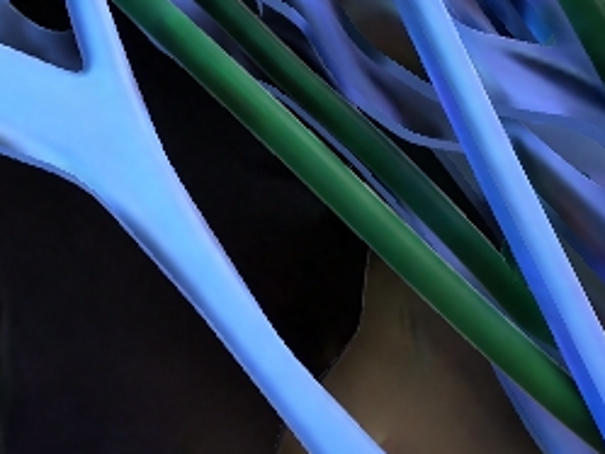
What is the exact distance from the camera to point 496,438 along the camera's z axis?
172mm

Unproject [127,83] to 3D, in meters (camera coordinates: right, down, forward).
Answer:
(-0.032, -0.026, 0.111)

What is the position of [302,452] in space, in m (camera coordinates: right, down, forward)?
(-0.001, 0.061, 0.166)

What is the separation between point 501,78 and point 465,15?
0.032 meters

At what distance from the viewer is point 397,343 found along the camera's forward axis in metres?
0.176

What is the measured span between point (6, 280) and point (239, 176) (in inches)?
2.65

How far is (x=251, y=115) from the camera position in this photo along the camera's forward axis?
124 mm

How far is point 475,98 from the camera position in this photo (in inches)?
5.23

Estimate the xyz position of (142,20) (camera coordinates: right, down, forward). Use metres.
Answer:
(-0.033, -0.042, 0.127)

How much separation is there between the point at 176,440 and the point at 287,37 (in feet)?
0.371

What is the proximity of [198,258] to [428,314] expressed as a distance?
0.095m

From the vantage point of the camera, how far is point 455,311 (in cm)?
12.2

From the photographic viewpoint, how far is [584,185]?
6.05 inches

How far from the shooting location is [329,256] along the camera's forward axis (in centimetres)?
16.0

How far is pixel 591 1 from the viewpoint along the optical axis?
14.8cm

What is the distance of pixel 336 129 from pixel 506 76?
40 millimetres

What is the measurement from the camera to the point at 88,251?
154mm

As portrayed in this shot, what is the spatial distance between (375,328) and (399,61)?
71 mm
